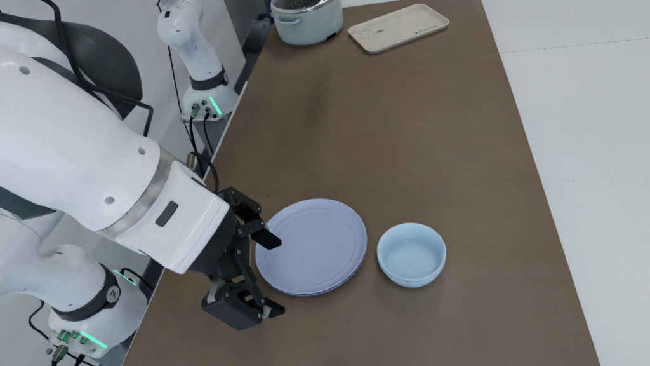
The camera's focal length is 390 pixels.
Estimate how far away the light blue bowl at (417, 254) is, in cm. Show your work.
Real span ≈ 12.1 cm
Edge pixels: (377, 252), (446, 252)
Apparent span = 446 - 377 = 69 px
Distance from the camera = focal length · real span / apparent span = 390 · 12.1 / 69 = 68.4 cm
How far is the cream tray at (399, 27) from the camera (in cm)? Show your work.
Real span ≈ 30.3 cm
Edge pixels: (357, 42), (439, 13)
Apparent span = √((439 - 357)² + (42 - 13)²) = 87 px
Distance from the camera = focal length · real span / apparent span = 390 · 30.3 / 87 = 135.8 cm
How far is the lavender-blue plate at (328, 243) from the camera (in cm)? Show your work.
Real span ≈ 22.8 cm
Edge pixels: (260, 271), (362, 220)
Apparent span = √((362 - 260)² + (271 - 220)²) = 114 px
Distance from the camera = focal length · real span / apparent span = 390 · 22.8 / 114 = 78.0 cm
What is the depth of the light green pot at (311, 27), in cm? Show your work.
Real span ≈ 24.0 cm
Edge pixels: (276, 25), (343, 21)
Apparent span = √((343 - 276)² + (25 - 21)²) = 67 px
Distance from the camera = focal length · real span / apparent span = 390 · 24.0 / 67 = 139.7 cm
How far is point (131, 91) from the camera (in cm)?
37.9
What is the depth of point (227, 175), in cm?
101.5
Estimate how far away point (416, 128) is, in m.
1.004
